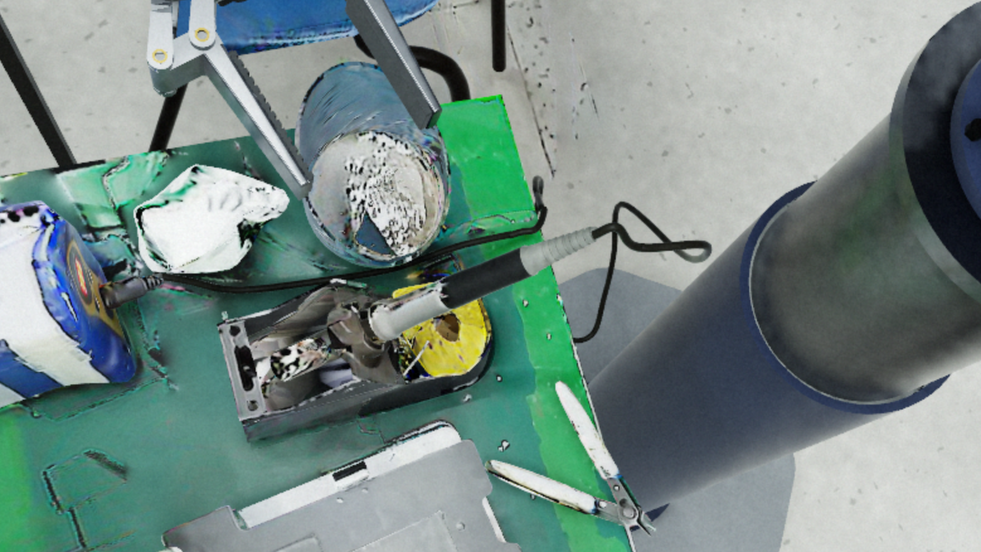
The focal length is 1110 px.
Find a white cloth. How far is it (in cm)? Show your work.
Position in the image: (183, 240)
Edge pixels: (147, 265), (259, 181)
Span in pixels = √((259 - 147)² + (265 - 181)²) = 140 px
True span ≈ 9.5 cm
Depth = focal length × true span / span in pixels = 1110 × 9.5 / 140 = 75.3 cm
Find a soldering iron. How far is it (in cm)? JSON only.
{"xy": [462, 287], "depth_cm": 62.7}
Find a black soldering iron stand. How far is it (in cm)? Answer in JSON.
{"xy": [290, 381], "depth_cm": 73.1}
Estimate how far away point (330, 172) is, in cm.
71.5
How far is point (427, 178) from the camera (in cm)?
72.6
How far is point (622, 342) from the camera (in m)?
1.562
